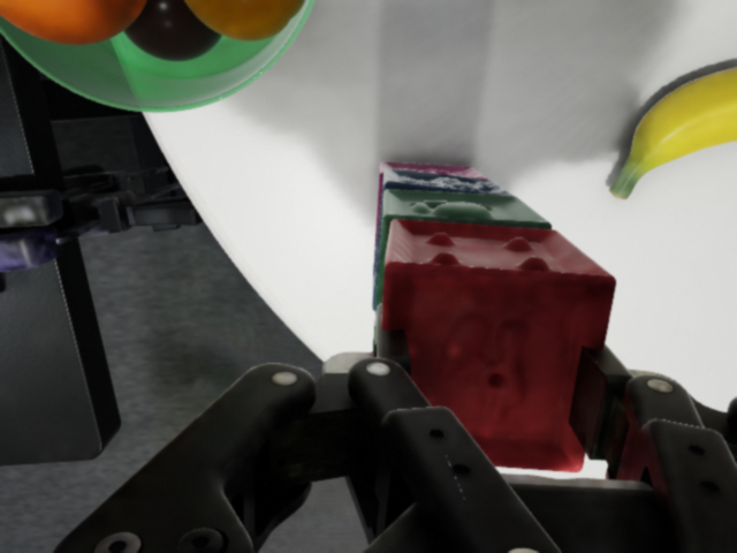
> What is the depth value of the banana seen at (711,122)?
300 mm
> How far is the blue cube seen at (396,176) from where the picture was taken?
279 mm
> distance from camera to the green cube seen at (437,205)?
222 mm
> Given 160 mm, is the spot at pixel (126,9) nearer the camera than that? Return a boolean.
false
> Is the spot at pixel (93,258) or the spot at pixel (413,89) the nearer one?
the spot at pixel (413,89)
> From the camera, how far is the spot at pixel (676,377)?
379 mm
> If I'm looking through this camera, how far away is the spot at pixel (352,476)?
123 mm
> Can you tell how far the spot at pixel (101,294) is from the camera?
1509 mm
